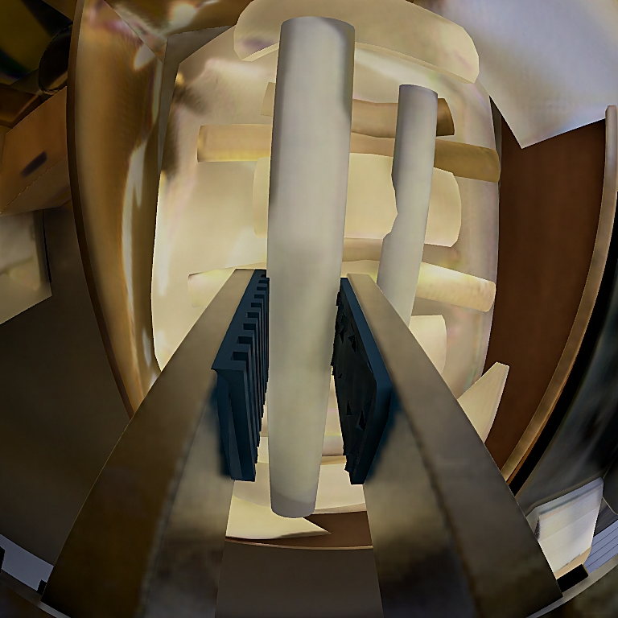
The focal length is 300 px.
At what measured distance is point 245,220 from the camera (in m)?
0.132

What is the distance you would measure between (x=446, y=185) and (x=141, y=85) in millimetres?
164

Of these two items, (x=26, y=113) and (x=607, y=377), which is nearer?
(x=607, y=377)

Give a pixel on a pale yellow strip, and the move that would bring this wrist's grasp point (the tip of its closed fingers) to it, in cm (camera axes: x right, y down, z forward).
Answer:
(436, 284), offset (5.4, -1.2, 4.0)

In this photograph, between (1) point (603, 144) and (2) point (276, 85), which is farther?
(1) point (603, 144)

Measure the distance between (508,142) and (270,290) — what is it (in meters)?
0.195

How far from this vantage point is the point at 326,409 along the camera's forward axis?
0.259 ft

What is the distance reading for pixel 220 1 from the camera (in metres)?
0.098

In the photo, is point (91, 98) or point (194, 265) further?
point (194, 265)

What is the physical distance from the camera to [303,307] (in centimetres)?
6.5

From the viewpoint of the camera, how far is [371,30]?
64 millimetres

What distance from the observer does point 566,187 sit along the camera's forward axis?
107 millimetres

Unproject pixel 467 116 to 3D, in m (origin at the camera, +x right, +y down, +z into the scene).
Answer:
(0.081, -0.098, 0.118)

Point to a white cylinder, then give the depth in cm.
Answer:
[291, 228], 6.0 cm

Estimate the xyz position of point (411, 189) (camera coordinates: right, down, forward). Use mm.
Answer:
(34, -40, 92)

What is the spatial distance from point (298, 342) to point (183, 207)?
99 mm

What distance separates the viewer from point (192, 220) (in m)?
0.130

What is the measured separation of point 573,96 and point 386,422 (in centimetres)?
14.8

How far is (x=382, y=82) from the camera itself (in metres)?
0.108
